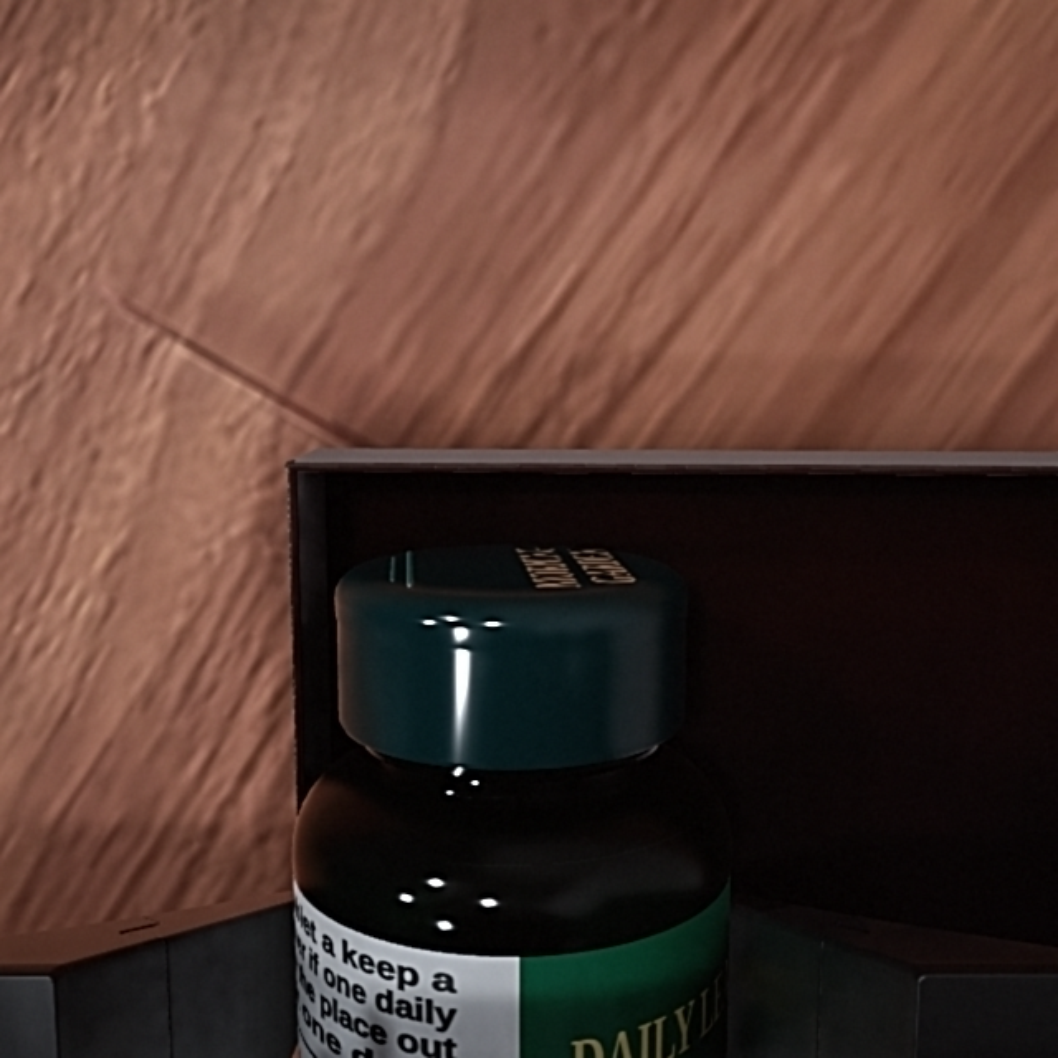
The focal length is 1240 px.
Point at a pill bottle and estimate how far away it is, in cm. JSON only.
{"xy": [576, 875], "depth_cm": 11.9}
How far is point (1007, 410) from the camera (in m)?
0.18
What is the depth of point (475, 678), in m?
0.12
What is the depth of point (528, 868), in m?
0.12
